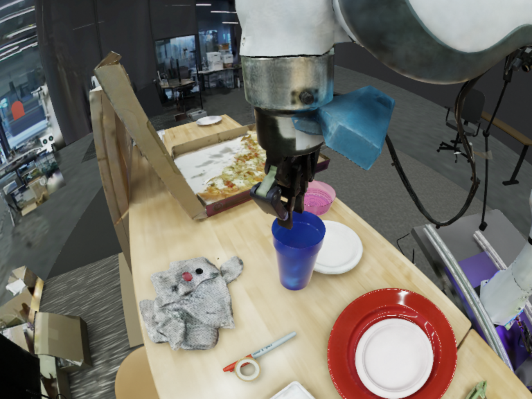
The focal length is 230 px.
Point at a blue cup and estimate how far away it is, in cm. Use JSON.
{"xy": [309, 233], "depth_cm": 42.3}
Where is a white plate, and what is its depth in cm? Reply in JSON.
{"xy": [386, 369], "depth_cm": 28.5}
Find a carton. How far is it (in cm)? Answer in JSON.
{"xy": [66, 344], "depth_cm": 84.1}
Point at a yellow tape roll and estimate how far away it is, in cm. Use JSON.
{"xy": [256, 375], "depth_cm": 29.8}
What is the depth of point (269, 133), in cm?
21.6
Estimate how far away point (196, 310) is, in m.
0.38
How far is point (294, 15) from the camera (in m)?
0.13
